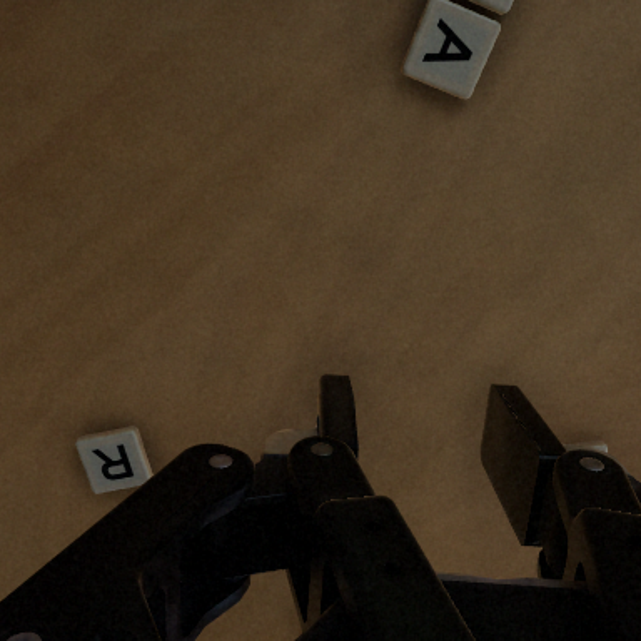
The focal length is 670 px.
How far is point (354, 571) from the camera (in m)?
0.085
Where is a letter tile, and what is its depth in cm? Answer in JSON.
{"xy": [449, 37], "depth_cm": 16.1}
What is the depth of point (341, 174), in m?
0.176
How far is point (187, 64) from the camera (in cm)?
16.7
